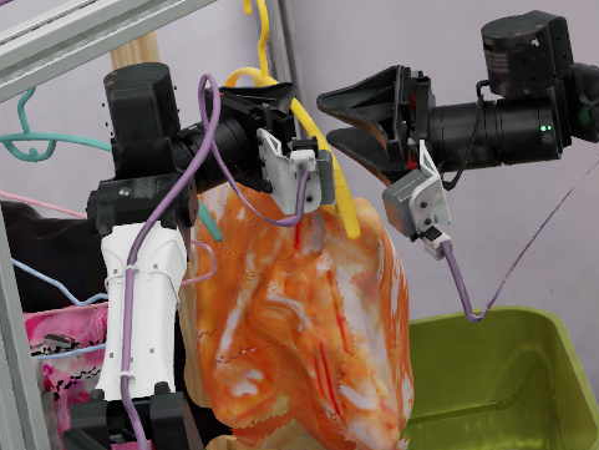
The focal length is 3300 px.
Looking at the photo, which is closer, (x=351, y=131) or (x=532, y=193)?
(x=351, y=131)

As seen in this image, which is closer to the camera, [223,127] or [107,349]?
[107,349]

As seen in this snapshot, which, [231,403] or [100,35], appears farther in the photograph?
[231,403]

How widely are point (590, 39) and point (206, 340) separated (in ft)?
1.821

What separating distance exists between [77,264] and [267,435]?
0.795ft

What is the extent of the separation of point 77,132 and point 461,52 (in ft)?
1.347

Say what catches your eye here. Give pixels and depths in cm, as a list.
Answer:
- teal hanger [35, 135]: 306.8 cm

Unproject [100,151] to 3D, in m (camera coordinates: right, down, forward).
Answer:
(-0.211, -0.078, 3.490)

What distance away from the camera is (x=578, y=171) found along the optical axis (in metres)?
3.393

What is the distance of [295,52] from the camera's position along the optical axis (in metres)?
3.630

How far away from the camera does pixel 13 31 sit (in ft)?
6.479

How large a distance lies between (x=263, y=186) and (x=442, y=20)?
0.679 m

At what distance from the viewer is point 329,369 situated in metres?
2.914

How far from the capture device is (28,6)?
3384 millimetres

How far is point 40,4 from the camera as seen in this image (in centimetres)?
339.6

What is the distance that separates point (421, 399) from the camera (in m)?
3.362

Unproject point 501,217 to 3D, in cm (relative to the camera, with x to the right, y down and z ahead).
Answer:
(21.4, -0.8, 350.4)

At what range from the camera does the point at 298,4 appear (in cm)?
360.6
